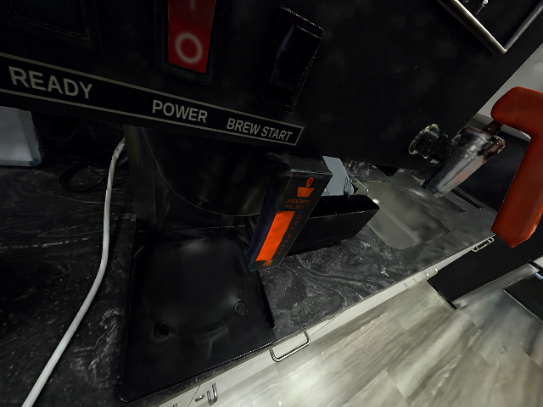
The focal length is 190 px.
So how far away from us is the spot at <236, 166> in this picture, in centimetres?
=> 11.4cm
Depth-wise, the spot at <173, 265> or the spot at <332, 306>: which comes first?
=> the spot at <173, 265>
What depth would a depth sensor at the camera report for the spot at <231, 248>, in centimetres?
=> 42.6cm
